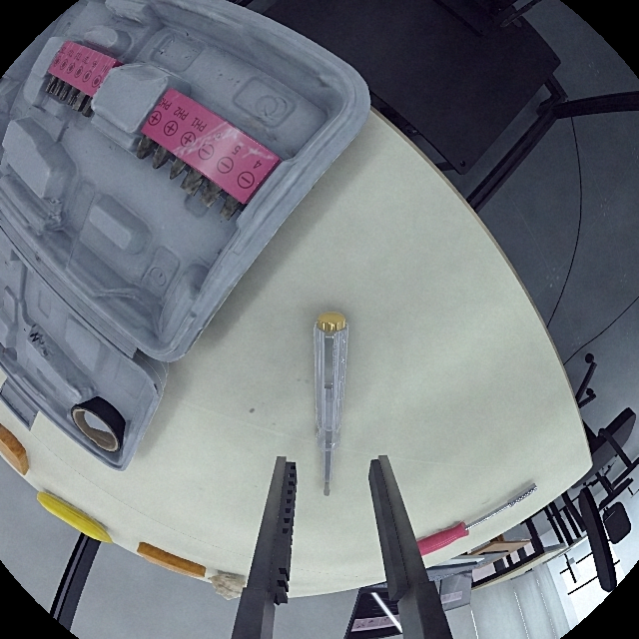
distance the pink screwdriver at (425, 542) and the brown bread slice at (197, 570)
Answer: 379 mm.
Tell me: the brown bread slice at (197, 570) or the clear test screwdriver at (326, 370), which is nearer the camera?
Answer: The clear test screwdriver.
Say how much deeper the pink screwdriver at (425, 542) sits than the black tape roll at (117, 425).
Answer: 91 mm.
From where the camera is, is the yellow banana at (96, 533) the more distant one compared to the point at (100, 470)? True or false?
Answer: True.
Given 200 mm, is the point at (175, 557) nearer the camera than that? True or false?
Answer: False.
